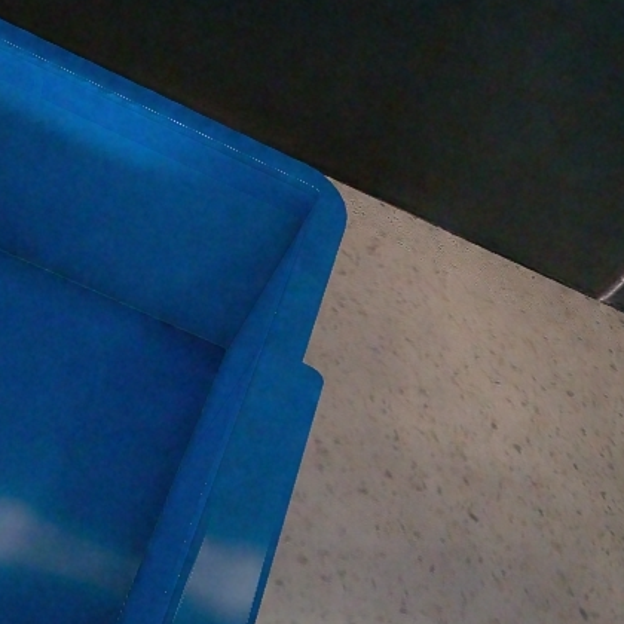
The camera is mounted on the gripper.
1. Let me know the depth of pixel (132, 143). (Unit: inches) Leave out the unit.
10.3
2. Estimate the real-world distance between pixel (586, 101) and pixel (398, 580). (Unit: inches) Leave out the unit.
8.9
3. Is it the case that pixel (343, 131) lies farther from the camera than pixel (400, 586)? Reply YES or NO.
YES
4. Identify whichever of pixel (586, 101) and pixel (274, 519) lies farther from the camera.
pixel (586, 101)
